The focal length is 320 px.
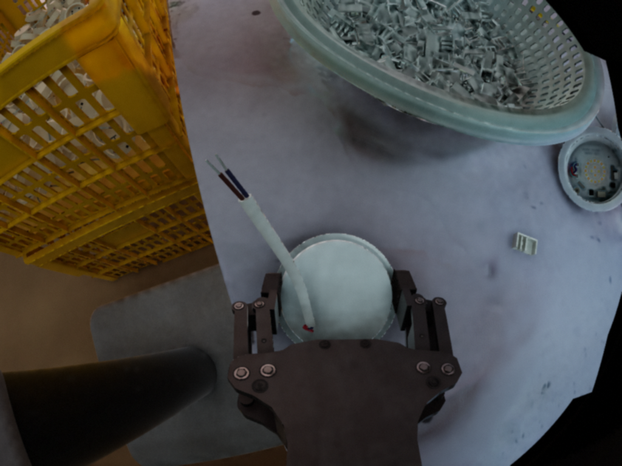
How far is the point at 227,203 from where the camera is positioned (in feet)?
0.730

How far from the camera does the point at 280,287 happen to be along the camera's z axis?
17.0cm

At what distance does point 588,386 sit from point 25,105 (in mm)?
676

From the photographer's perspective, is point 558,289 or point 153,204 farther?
point 153,204

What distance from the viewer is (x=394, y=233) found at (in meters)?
0.214

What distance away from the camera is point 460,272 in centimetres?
20.5

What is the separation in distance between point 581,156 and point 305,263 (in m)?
0.263

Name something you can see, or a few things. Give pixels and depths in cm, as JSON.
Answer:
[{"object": "yellow crate", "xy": [84, 236], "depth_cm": 63.3}, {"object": "small white plastic component", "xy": [530, 244], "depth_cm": 20.7}, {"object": "white round lamp housing", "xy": [344, 283], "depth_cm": 16.7}, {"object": "pale green basket", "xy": [546, 120], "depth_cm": 13.4}]

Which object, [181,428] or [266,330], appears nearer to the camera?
[266,330]

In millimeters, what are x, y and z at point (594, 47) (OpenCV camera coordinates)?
(13, -9, 9)

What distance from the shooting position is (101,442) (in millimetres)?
255

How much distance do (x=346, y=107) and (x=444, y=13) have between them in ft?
0.488

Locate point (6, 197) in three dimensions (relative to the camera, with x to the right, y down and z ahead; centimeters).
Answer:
(-55.6, -6.5, 40.1)

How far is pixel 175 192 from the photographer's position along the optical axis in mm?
639

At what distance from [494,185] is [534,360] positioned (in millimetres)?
138

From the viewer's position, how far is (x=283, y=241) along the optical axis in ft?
0.703

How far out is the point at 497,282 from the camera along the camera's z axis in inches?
7.97
